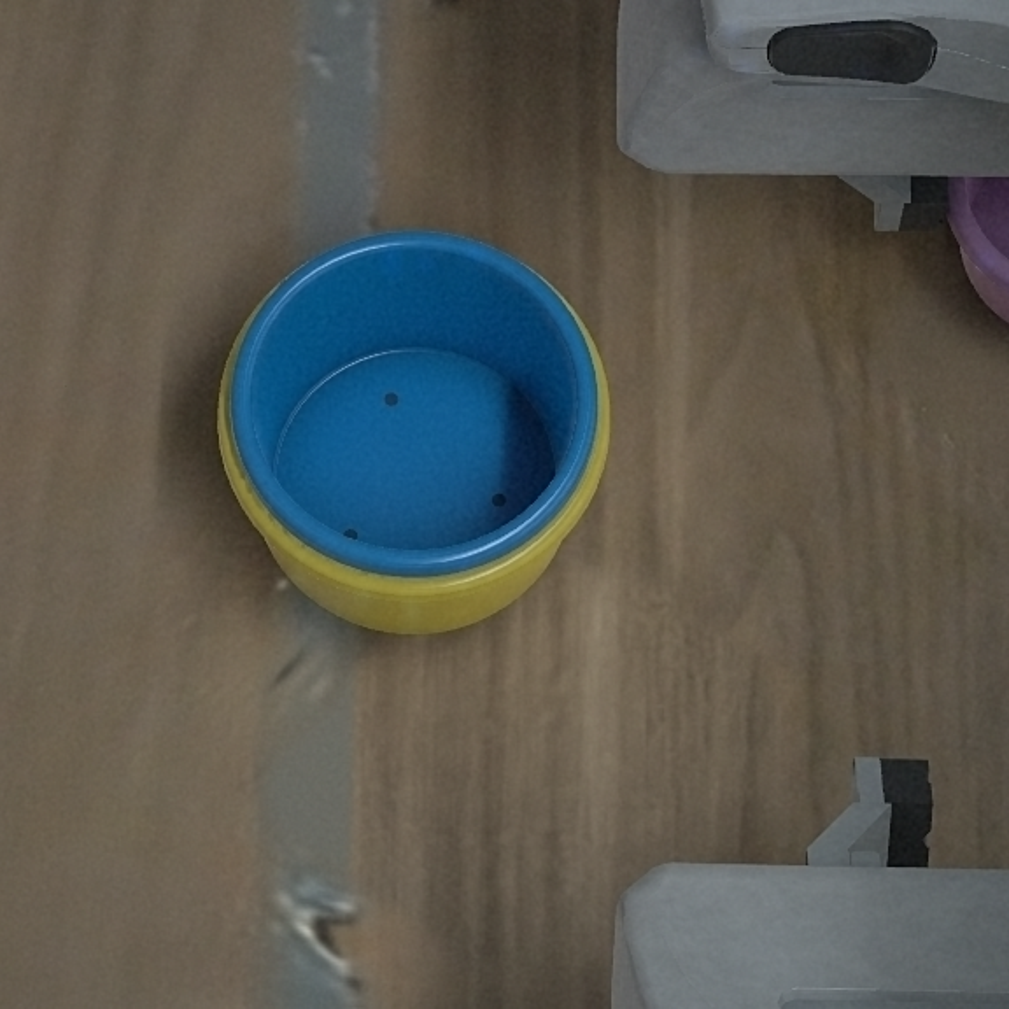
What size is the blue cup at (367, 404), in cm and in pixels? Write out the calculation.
Real span: about 7.6 cm
Edge pixels: (229, 404), (597, 404)
Span in the image = 597 - 229 = 368 px
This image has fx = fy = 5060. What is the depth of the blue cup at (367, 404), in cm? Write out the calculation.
Distance = focal length * real span / span in the image = 5060 * 7.6 / 368 = 104.5 cm
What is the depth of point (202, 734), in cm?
107.0
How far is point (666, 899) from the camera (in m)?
0.932
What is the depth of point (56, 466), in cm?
109.2
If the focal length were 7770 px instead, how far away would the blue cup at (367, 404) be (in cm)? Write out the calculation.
Distance = focal length * real span / span in the image = 7770 * 7.6 / 368 = 160.5 cm
